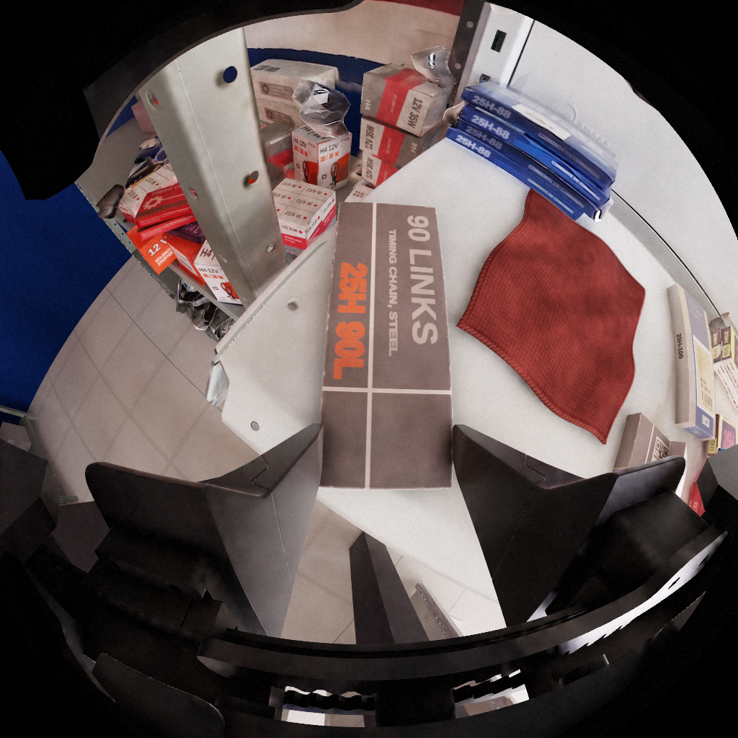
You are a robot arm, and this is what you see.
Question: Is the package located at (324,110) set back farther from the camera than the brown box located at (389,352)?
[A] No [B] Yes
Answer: B

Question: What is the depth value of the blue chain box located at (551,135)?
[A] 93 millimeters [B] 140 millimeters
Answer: B

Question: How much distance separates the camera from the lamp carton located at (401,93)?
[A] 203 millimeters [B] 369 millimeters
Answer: A

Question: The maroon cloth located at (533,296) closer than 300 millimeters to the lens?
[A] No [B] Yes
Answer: B

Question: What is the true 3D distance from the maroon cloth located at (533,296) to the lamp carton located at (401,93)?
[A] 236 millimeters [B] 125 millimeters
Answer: A

